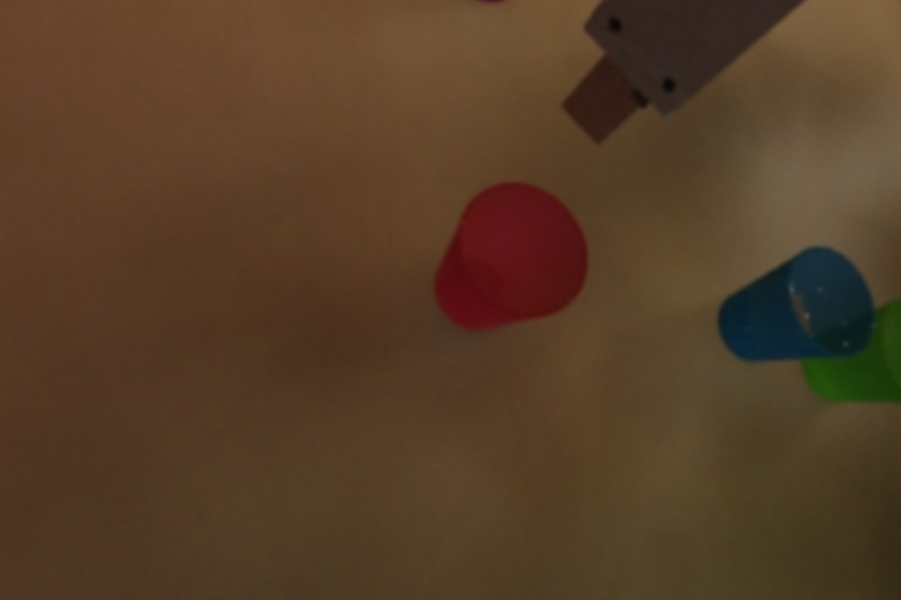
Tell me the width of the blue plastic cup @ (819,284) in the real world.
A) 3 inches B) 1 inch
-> A)
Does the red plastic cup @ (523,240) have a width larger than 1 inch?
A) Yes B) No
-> A)
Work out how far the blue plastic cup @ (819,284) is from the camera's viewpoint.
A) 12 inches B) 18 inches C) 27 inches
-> B)
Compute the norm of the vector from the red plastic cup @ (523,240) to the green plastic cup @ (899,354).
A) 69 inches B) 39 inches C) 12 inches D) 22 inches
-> C)
